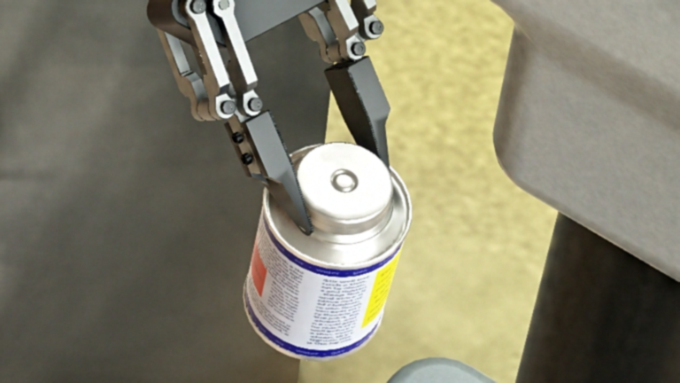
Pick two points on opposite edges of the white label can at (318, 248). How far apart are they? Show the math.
Physical span ≈ 6.4 cm
Endpoints: (257, 230), (394, 272)
Apparent span = √((394 - 257)² + (272 - 230)²) = 143 px
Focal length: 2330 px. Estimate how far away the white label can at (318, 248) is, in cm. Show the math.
Distance = focal length · physical span / apparent span = 2330 · 6.4 / 143 = 104.3 cm
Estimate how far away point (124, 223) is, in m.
2.189
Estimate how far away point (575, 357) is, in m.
1.541
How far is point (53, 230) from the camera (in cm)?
217.9
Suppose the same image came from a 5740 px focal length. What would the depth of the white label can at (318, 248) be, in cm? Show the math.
Distance = focal length · physical span / apparent span = 5740 · 6.4 / 143 = 256.9 cm
